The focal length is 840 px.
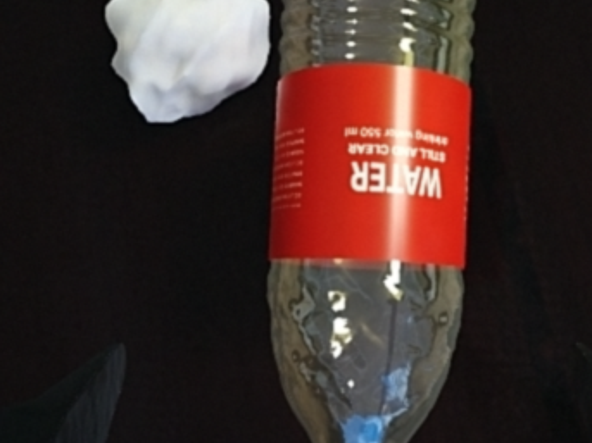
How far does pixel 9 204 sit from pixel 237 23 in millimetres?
136

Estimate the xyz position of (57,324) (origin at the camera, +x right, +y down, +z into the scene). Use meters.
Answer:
(-0.097, 0.042, 0.349)

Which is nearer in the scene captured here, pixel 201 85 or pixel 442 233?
pixel 442 233

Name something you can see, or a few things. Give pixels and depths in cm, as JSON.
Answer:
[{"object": "crumpled white paper", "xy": [216, 19], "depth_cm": 29.9}, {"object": "clear plastic bottle", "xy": [385, 233], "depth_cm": 23.6}]

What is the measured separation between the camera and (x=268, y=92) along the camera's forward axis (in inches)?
12.69

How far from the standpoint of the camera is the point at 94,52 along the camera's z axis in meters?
0.358

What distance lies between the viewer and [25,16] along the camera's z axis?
1.233ft

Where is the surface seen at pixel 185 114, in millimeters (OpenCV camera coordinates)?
(-42, -40, 323)

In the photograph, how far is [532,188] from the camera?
27.7 cm

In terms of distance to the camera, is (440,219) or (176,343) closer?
(440,219)

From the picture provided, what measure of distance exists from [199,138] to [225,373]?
91 mm

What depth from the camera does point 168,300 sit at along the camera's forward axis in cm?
33.0

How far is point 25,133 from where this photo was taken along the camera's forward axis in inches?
14.49

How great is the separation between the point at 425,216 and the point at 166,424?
0.474 ft

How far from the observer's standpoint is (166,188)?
0.336m

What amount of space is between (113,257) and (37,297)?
0.040 meters

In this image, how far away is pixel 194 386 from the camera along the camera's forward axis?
320mm
